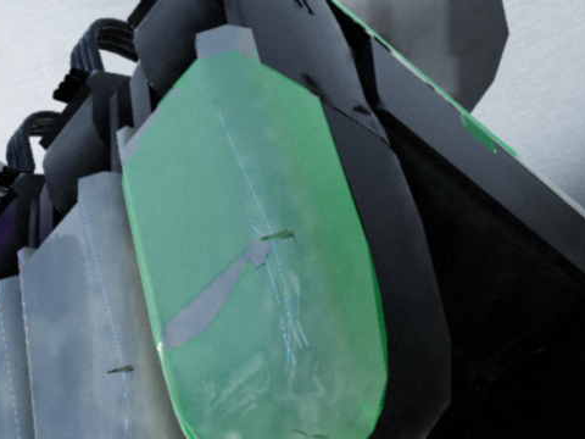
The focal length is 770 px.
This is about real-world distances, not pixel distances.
The distance of pixel (74,70) from pixel (577,394) is about 6.3 cm.
The distance of pixel (373,120) from pixel (184,45) is about 1.7 cm.
The distance of pixel (43,257) from pixel (112,87) is about 2.2 cm.
The distance from the camera to pixel (184,45) is 6.6 cm.
The scene depth at pixel (43,257) is 7.0 cm.
The scene depth at pixel (112,87) is 8.3 cm.
The image puts pixel (373,120) at a depth of 6.5 cm.
Relative to the camera, pixel (146,435) sits at a depth of 5.5 cm.
